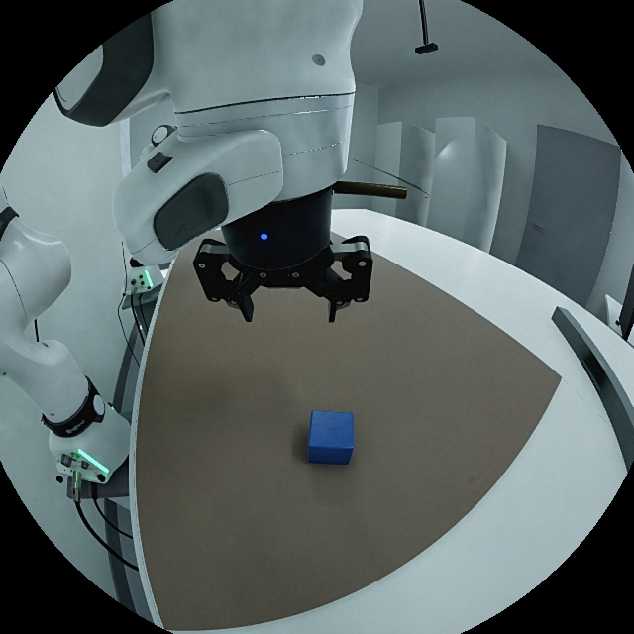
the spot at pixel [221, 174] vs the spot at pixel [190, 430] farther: the spot at pixel [190, 430]
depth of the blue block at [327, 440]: 234 mm
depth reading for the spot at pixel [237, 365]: 395 mm
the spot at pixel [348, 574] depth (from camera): 138 mm
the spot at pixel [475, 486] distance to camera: 204 mm
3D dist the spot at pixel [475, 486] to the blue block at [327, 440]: 210 mm
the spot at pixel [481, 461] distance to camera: 232 mm
